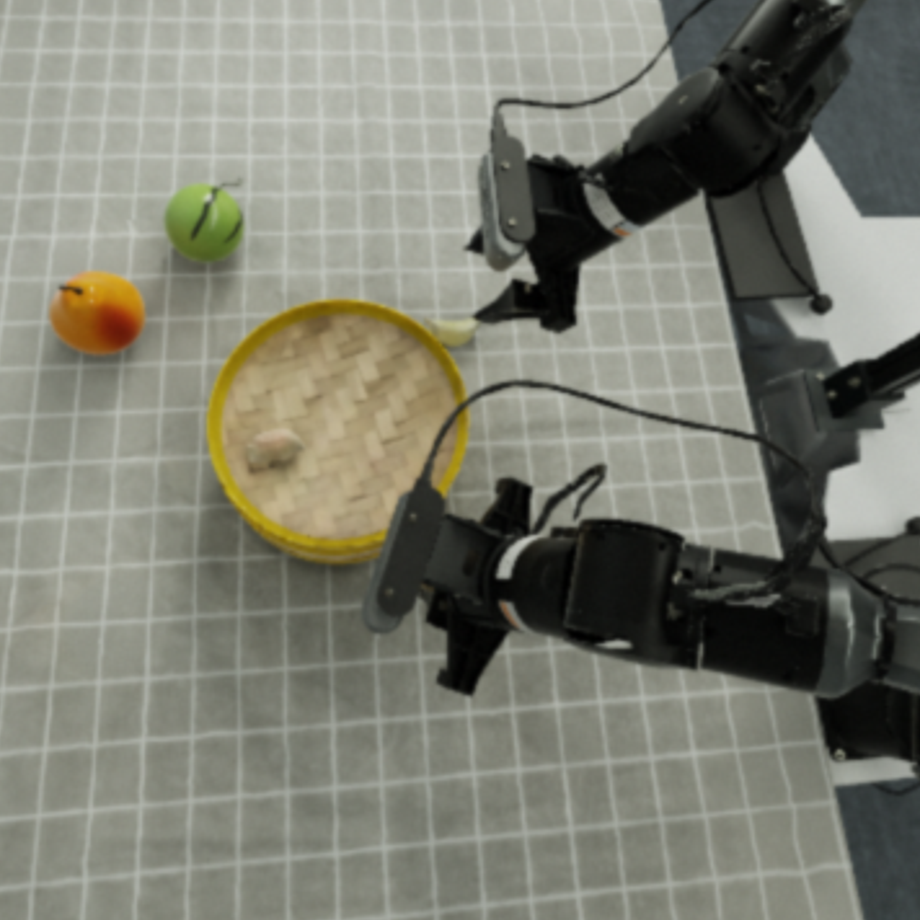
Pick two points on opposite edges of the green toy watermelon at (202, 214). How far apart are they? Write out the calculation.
Physical size ≈ 7.4 cm
Edges: (201, 183), (206, 263)
Size in pixels = √((206 - 201)² + (263 - 183)²) = 80 px
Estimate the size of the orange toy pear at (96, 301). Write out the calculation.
Physical size ≈ 7.4 cm
Edges: (96, 271), (96, 354)
Size in pixels = 354 - 271 = 83 px
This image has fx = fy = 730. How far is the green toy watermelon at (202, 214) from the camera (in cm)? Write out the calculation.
Depth = focal length × physical size / size in pixels = 730 × 7.4 / 80 = 67.5 cm
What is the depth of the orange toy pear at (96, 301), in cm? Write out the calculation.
Depth = focal length × physical size / size in pixels = 730 × 7.4 / 83 = 65.1 cm
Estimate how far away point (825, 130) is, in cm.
184.4
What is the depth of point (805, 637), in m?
0.31
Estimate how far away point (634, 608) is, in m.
0.33
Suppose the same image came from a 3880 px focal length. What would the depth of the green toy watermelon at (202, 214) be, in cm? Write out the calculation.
Depth = focal length × physical size / size in pixels = 3880 × 7.4 / 80 = 358.9 cm
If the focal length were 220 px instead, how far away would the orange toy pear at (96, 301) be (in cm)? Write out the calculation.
Depth = focal length × physical size / size in pixels = 220 × 7.4 / 83 = 19.6 cm
